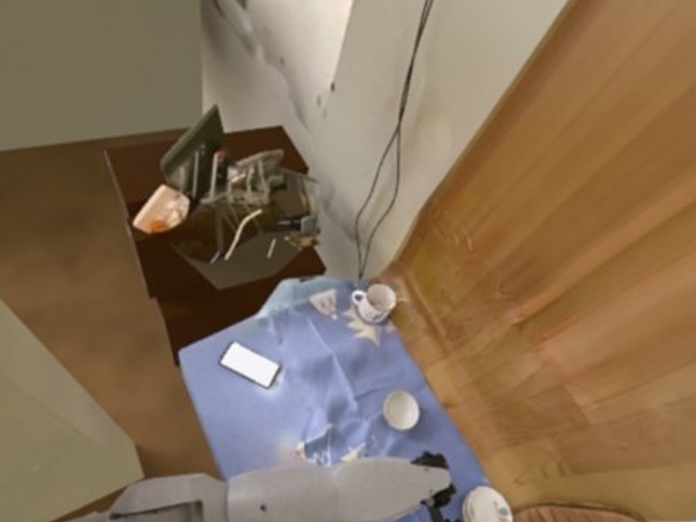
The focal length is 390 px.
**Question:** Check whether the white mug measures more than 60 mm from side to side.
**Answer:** Yep

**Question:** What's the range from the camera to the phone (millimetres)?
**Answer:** 947 mm

